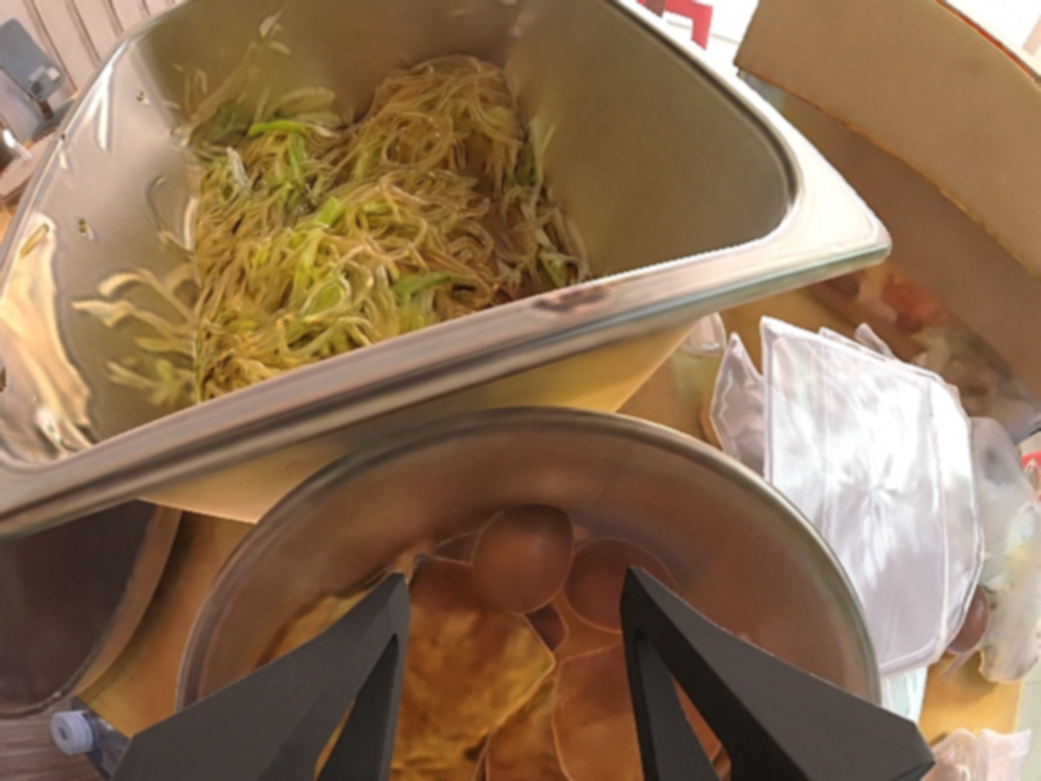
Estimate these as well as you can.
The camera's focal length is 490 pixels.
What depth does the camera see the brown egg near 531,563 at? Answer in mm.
164
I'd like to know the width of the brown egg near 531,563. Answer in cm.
3.6
